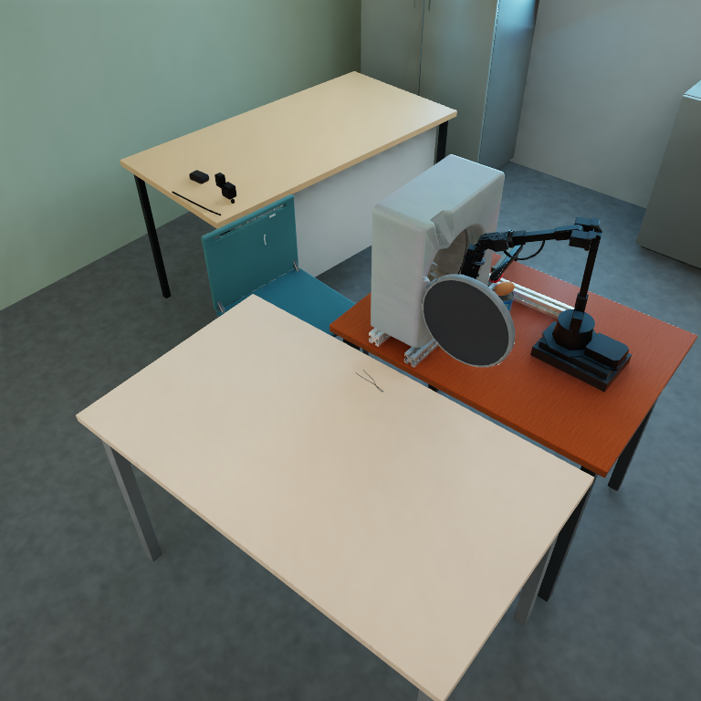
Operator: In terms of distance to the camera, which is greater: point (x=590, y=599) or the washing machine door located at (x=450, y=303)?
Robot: point (x=590, y=599)
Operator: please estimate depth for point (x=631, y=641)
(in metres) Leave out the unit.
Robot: 2.17
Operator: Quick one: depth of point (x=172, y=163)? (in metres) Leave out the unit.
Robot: 2.94
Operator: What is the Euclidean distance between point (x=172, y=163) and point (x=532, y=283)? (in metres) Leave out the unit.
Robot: 1.60
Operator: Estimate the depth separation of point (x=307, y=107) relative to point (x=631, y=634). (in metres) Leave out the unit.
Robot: 1.16
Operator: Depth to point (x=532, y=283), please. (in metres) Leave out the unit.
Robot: 2.31
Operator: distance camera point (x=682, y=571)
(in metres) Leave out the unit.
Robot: 2.35
